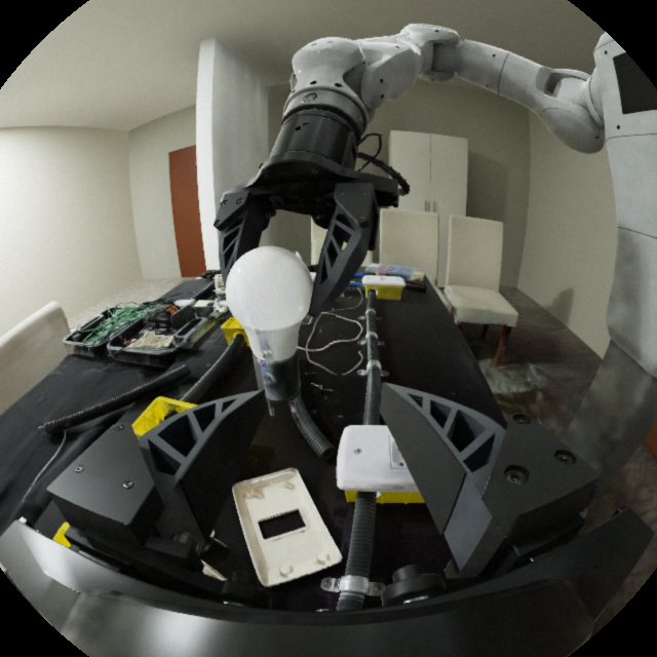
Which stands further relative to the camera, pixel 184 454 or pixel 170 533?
pixel 184 454

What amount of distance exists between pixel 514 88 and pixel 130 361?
0.89 m

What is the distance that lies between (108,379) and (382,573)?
22.87 inches

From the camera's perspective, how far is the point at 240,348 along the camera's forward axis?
524 millimetres

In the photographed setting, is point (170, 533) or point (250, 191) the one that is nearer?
point (170, 533)

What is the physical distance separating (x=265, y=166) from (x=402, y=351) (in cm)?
40.9

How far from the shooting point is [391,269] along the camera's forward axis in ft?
3.15

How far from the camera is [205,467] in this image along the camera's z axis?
65 millimetres

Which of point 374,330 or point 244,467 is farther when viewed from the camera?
point 374,330

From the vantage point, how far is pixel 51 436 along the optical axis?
0.28 m

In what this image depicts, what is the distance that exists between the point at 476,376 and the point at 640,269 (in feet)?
1.02

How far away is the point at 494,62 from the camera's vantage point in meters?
0.24

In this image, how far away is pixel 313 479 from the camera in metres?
0.27

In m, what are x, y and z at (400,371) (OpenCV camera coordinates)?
(0.120, 0.071, 0.449)

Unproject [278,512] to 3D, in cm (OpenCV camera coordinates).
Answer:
(-4.8, 17.9, 22.9)

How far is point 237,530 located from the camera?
20.9 centimetres

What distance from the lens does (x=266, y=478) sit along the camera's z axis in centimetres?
26.4
